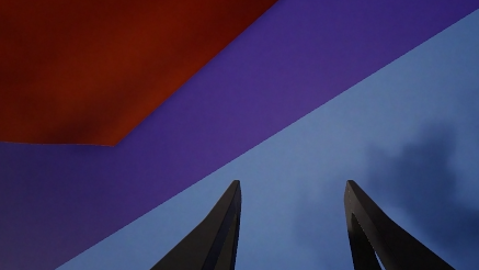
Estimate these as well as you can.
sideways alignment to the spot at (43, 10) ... left: 27.0 centimeters
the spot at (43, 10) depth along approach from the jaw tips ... 23.1 centimeters
